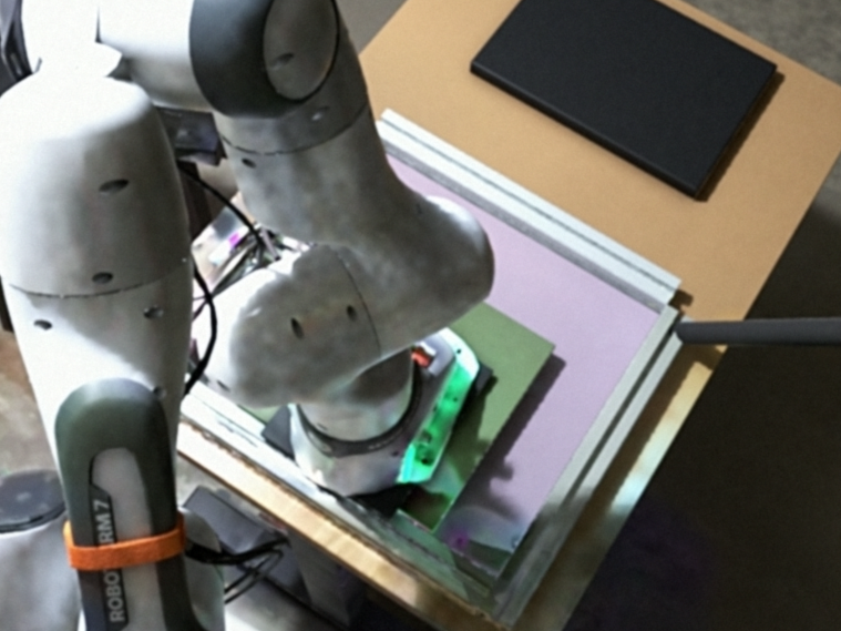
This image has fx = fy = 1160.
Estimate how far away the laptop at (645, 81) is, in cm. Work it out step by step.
Actual size ≈ 34.0 cm
Edges: (514, 6), (736, 133)
Size in pixels = √((736 − 514)² + (133 − 6)²) = 256 px
Depth = focal length × actual size ÷ size in pixels = 1160 × 34.0 ÷ 256 = 154.1 cm
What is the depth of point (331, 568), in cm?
148.2
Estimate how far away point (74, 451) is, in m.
0.65
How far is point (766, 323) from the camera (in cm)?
121.6
